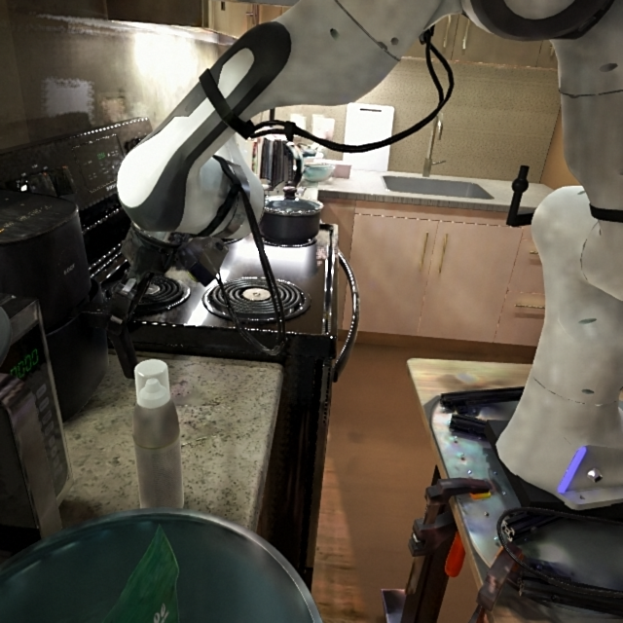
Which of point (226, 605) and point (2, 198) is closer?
point (226, 605)

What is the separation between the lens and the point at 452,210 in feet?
7.808

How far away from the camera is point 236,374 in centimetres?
90.5

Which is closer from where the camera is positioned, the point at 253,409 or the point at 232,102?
the point at 232,102

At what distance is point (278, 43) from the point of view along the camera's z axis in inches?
18.00

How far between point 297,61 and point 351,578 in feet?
4.852

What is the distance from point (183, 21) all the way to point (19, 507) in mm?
1356

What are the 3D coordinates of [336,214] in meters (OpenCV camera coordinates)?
(0.121, -0.471, 2.415)

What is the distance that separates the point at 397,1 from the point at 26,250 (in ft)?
1.728

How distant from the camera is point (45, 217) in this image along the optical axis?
0.720 meters

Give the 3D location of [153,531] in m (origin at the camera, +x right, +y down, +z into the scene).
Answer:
(-0.150, 0.209, 0.471)

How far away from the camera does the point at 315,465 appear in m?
1.061

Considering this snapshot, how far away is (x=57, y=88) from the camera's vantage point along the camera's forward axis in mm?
1183

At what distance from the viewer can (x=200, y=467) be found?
2.271 ft

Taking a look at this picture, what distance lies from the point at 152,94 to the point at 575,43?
1.654 meters

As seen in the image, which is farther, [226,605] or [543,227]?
[543,227]

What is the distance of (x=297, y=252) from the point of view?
1.366 metres
